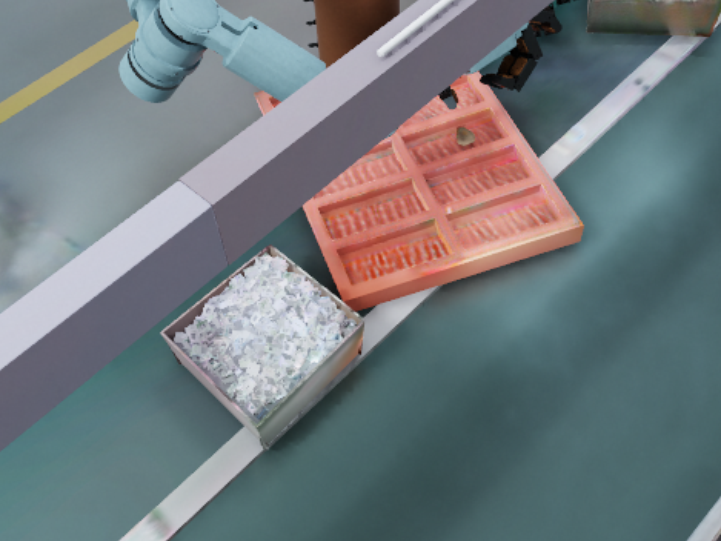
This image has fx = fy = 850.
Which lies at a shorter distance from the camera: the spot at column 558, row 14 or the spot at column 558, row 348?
the spot at column 558, row 348
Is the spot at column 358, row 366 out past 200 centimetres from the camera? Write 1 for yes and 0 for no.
0
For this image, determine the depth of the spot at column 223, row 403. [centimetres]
approx. 105.4 centimetres
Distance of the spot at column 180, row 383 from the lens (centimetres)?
approx. 109.1 centimetres
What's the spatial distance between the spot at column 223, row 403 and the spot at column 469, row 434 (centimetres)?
approx. 30.4 centimetres
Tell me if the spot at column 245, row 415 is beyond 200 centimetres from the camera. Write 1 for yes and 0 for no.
0
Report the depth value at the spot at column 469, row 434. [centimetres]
approx. 105.0 centimetres
